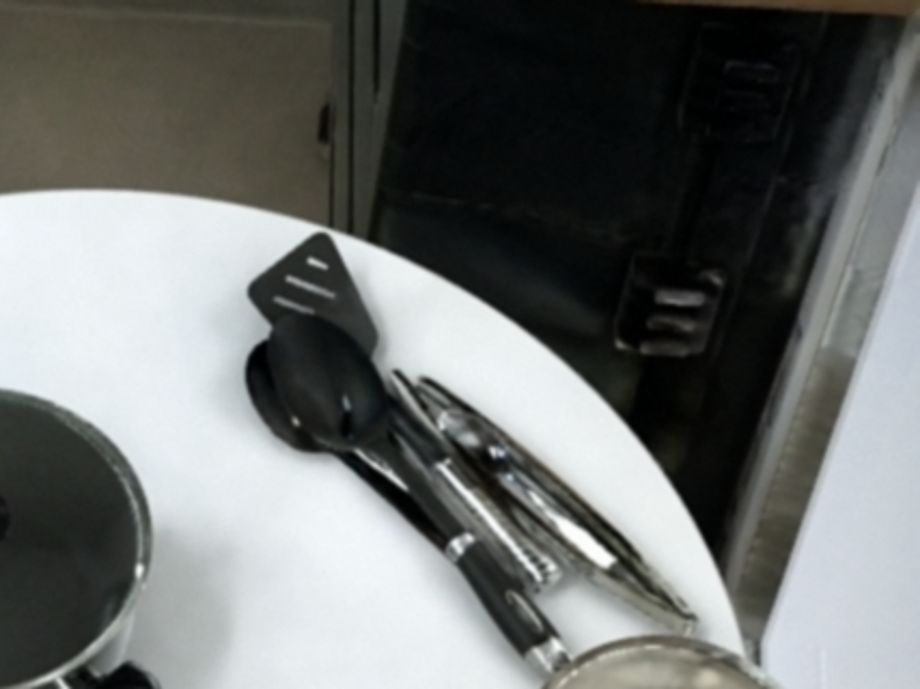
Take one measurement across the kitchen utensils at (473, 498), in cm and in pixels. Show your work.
Real size ≈ 18.0 cm
Edges: (390, 408), (553, 585)
Size in pixels = sqrt((553 - 390)^2 + (585 - 408)^2) = 241 px
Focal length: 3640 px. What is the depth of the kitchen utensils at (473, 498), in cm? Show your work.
Distance from the camera = focal length * real size / size in pixels = 3640 * 18.0 / 241 = 271.9 cm
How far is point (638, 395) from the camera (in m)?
3.139
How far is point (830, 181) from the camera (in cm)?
287.9
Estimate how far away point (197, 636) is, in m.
2.530
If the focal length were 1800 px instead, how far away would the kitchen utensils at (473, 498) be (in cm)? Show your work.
Distance from the camera = focal length * real size / size in pixels = 1800 * 18.0 / 241 = 134.4 cm
